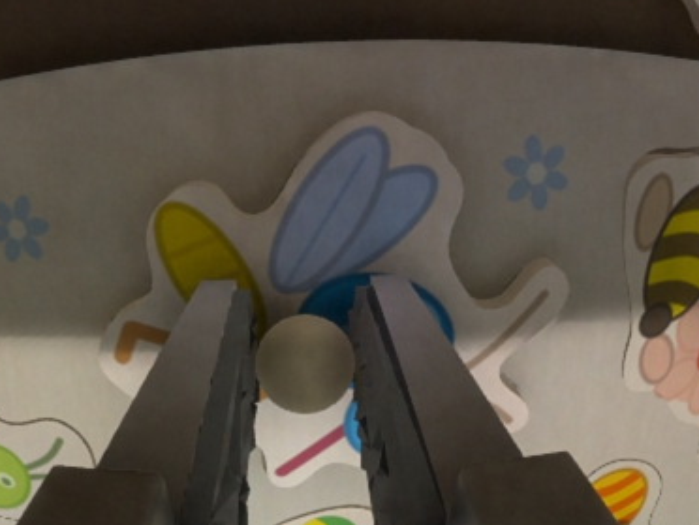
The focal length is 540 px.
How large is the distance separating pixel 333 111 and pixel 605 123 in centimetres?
4.0

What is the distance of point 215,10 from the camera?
0.066 metres

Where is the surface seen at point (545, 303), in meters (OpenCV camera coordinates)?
(0.029, 0.006, 0.076)

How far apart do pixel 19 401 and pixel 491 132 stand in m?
0.086

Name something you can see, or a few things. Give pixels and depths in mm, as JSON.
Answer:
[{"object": "puzzle board", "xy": [91, 174], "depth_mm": 65}]

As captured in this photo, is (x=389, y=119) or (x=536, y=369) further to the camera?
(x=536, y=369)

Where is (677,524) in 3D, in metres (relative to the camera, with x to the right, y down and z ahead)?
(0.087, 0.066, 0.110)

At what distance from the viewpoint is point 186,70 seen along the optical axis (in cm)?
6.2

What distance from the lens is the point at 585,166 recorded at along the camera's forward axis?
2.86 inches

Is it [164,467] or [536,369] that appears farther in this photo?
[536,369]

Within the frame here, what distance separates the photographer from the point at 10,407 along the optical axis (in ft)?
0.255

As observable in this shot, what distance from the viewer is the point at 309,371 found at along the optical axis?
2.38 inches

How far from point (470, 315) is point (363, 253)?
18 mm

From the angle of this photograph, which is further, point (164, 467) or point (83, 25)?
point (83, 25)

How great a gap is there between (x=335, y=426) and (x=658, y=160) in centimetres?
6.5

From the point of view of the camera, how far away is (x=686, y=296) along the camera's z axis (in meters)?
0.083

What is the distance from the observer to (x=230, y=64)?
2.47 inches

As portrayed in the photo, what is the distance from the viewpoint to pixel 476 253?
0.076m
